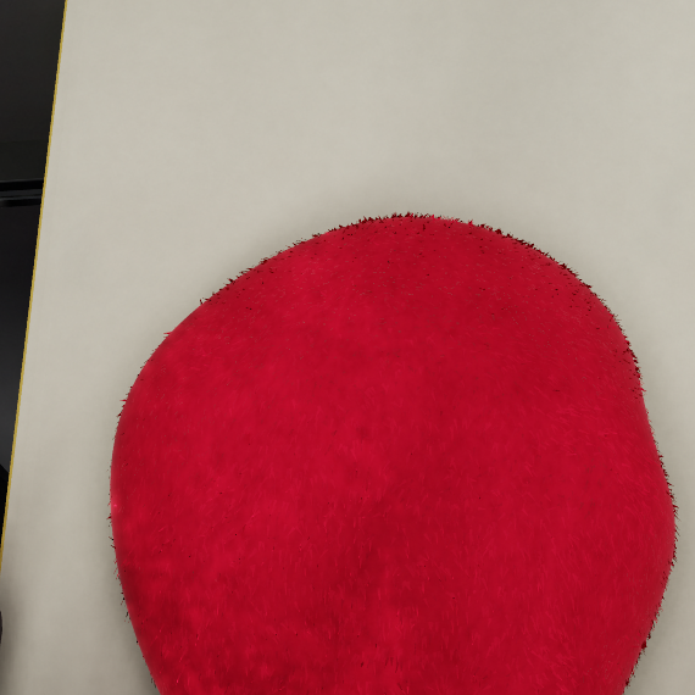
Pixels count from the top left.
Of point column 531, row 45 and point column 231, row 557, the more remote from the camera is point column 531, row 45.
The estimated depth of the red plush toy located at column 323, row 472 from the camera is 10.6 cm.
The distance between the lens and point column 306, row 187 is 16.4 cm.
